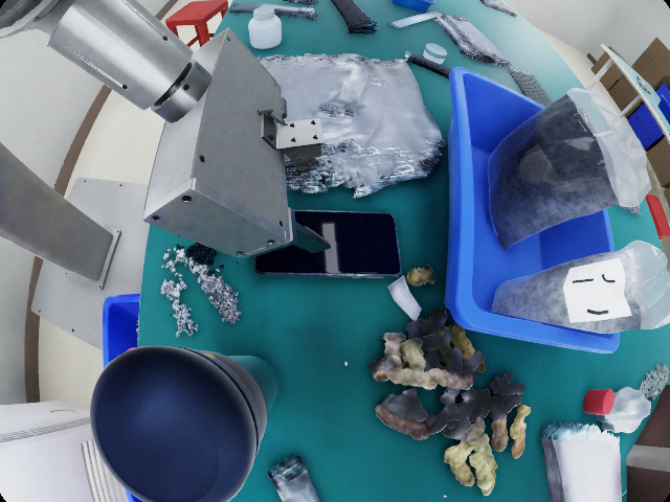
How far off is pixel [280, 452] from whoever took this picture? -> 10.1 inches.
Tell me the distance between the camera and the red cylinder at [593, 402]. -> 10.6 inches.
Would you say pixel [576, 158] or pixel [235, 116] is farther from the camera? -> Pixel [576, 158].
